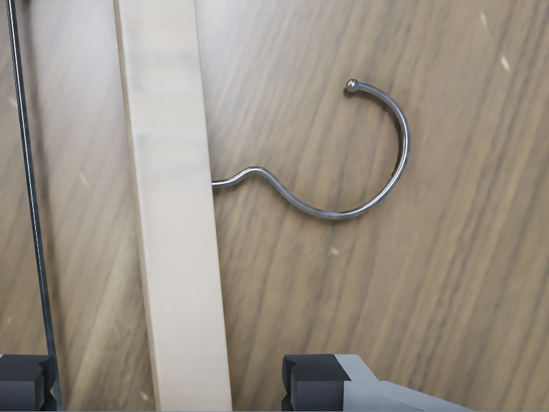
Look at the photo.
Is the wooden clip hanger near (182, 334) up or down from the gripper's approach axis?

down

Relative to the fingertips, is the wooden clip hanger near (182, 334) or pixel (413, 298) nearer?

wooden clip hanger

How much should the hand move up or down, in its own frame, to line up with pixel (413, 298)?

1.1 cm down

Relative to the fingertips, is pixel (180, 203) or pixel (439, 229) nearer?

pixel (180, 203)

